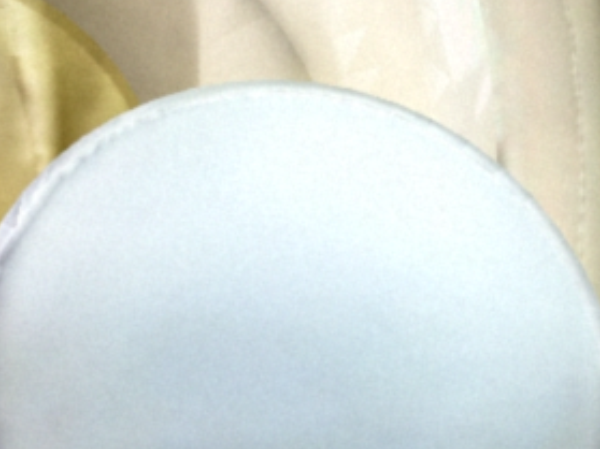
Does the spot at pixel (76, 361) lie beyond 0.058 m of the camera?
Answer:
yep
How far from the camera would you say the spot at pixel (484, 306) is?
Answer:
0.073 m
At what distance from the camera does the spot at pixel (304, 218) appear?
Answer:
0.074 m
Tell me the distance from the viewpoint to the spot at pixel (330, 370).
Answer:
0.072 m
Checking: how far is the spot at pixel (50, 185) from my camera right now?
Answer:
0.075 m
